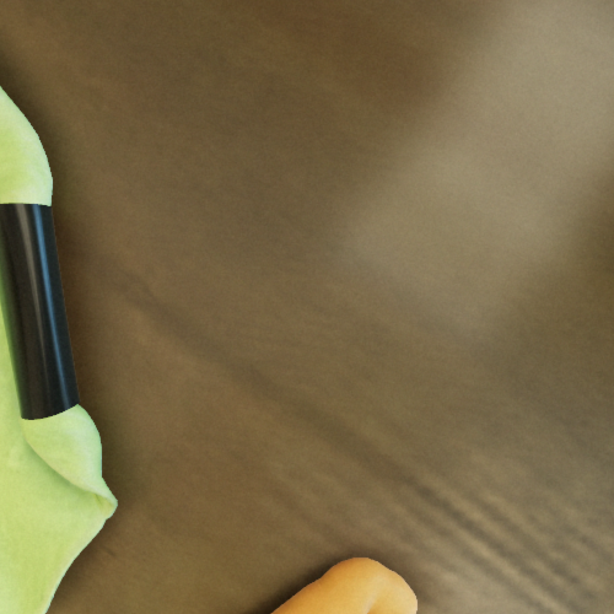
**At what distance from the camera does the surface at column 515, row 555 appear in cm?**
13.3

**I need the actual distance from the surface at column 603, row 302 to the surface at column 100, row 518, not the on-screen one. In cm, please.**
12.4

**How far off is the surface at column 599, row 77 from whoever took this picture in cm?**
13.4

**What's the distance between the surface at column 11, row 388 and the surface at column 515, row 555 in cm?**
12.2

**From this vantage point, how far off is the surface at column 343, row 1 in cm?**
13.2

